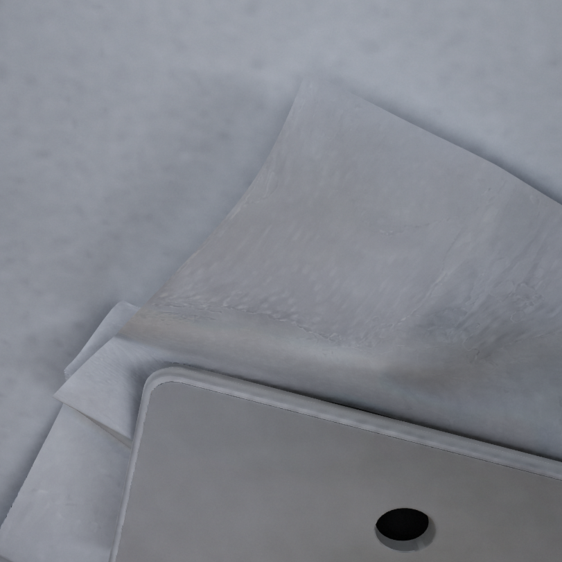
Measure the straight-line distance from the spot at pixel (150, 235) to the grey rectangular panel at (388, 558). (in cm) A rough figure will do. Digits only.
13
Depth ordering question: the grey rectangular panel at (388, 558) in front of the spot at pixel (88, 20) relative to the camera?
No
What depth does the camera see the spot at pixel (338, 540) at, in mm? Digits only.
337
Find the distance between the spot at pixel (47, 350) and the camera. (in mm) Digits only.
355
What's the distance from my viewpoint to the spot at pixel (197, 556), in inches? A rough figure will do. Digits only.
14
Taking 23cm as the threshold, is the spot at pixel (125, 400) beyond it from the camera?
Yes
